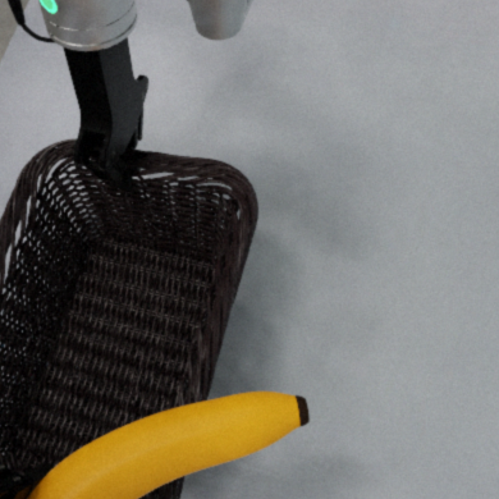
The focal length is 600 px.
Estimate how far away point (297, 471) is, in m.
0.475
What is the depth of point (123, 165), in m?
0.457
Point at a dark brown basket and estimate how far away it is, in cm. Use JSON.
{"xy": [140, 316], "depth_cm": 52.9}
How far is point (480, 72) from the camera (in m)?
0.585
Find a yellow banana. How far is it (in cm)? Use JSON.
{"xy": [154, 440], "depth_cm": 32.4}
